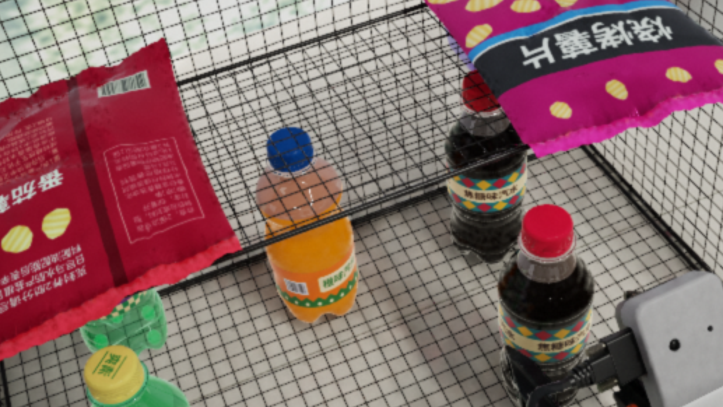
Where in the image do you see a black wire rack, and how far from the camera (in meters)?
[237,266], 0.763 meters

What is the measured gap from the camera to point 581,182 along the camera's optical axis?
790 mm

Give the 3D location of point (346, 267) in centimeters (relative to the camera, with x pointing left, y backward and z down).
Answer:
(1.0, -68.1, 4.4)

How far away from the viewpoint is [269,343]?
709 mm

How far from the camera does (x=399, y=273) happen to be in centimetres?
74.2

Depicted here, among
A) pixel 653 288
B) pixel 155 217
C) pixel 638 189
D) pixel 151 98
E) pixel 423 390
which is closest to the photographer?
pixel 653 288

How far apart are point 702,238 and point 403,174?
0.240m

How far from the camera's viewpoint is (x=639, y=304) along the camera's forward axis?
452mm

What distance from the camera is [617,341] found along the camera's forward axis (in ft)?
1.497

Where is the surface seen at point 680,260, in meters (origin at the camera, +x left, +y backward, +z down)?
(-0.233, -0.723, 0.042)

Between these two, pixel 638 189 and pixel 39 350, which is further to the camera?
pixel 638 189

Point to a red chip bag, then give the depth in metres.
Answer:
[73,234], 0.494 metres

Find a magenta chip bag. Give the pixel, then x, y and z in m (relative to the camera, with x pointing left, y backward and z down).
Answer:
(578, 14), at (-0.126, -0.574, -0.110)

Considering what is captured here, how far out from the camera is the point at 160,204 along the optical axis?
50.6cm

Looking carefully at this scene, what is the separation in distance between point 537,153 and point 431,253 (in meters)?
0.257

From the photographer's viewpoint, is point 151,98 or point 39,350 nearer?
point 151,98

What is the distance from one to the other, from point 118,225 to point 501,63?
0.231 metres

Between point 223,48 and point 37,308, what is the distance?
21.38 inches

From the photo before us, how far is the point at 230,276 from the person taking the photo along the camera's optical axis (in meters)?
0.761

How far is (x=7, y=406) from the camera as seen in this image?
0.694 m
